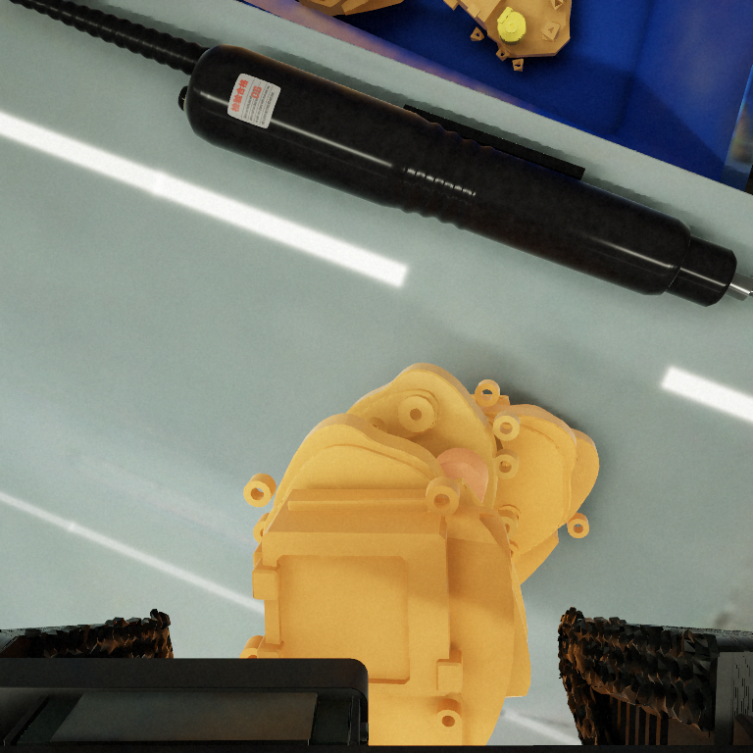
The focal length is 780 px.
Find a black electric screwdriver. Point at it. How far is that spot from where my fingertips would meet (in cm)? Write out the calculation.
Where the fingertips would meet: at (368, 647), depth ≈ 18.5 cm
Black electric screwdriver: at (583, 221), depth ≈ 27.3 cm
Forward = object depth - fingertip depth = 27.3 - 18.5 = 8.8 cm
Right of the fingertips ≈ 7.4 cm
Down from the fingertips ≈ -11.8 cm
Total distance = √(forward² + right² + down²) = √(8.8² + 7.4² + (-11.8)²) = 16.5 cm
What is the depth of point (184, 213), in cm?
33.3
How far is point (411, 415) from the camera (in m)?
0.251
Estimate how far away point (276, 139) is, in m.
0.281
